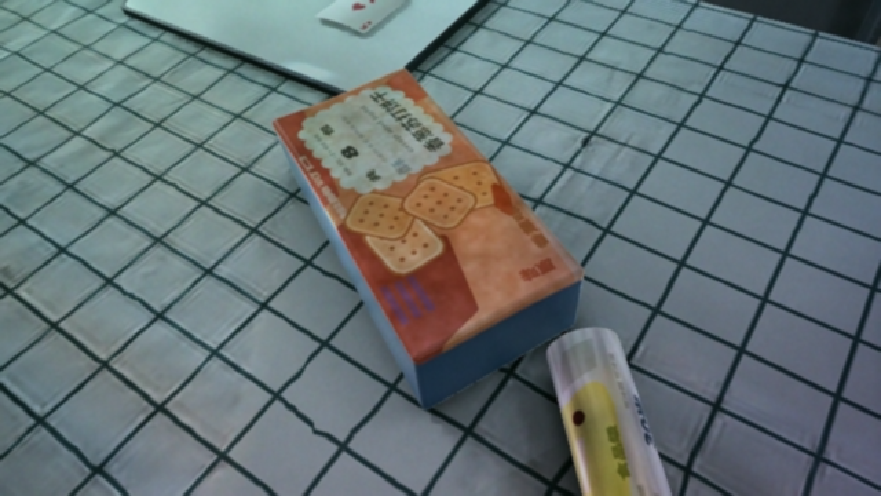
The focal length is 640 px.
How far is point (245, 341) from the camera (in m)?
0.359
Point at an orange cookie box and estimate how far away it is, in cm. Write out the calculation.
Location: (393, 183)
Edges: (344, 268), (504, 179)
Size in the image = √((504 - 344)² + (268 - 179)²) = 183 px
Actual size ≈ 10.1 cm
Depth = focal length · actual size / size in the image = 640 · 10.1 / 183 = 35.3 cm
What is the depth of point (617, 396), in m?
0.279
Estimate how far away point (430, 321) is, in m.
0.295
